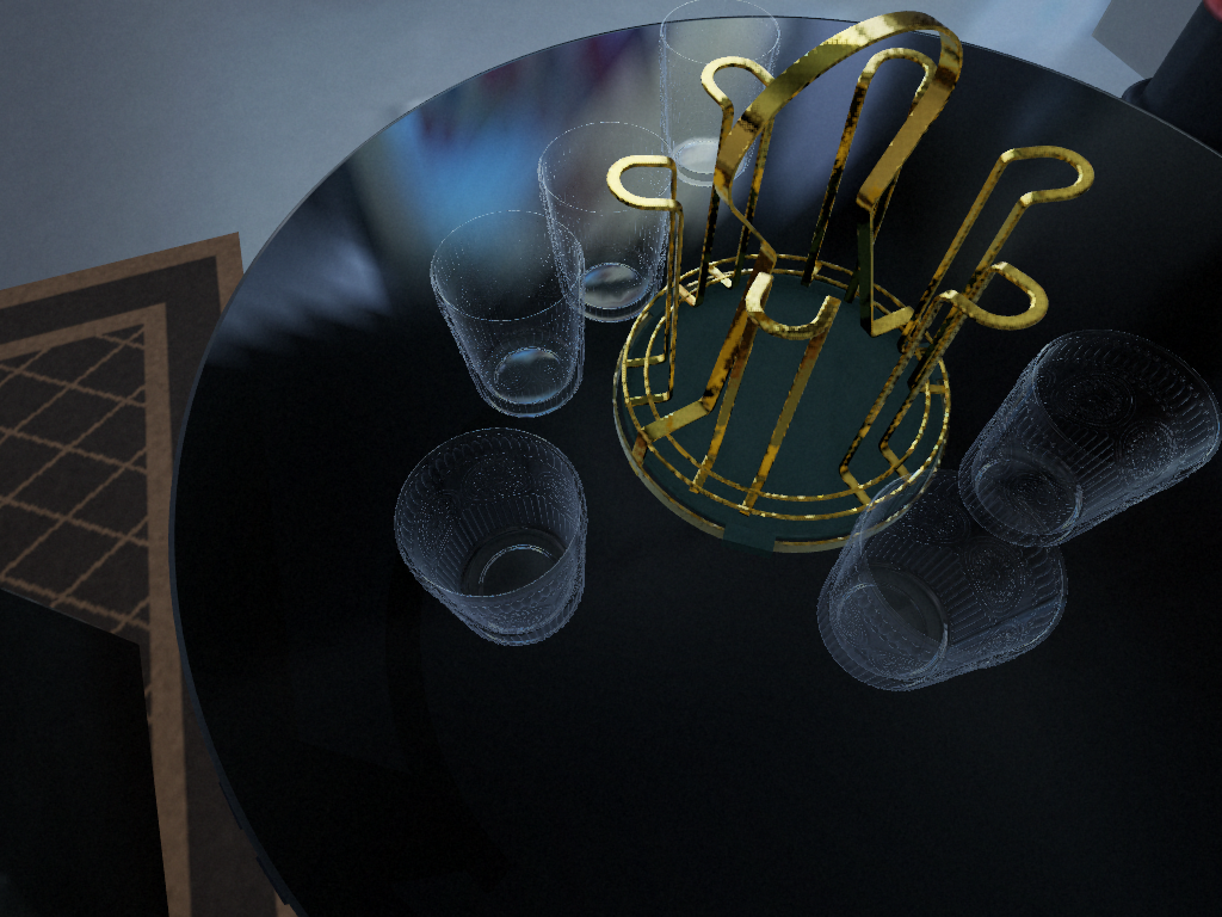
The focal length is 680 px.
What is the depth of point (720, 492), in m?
0.39
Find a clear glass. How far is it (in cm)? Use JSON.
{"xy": [495, 555], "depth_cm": 36.5}
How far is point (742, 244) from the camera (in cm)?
38.7
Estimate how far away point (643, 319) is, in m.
0.44
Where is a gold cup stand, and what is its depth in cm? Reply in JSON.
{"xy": [777, 407], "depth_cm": 41.3}
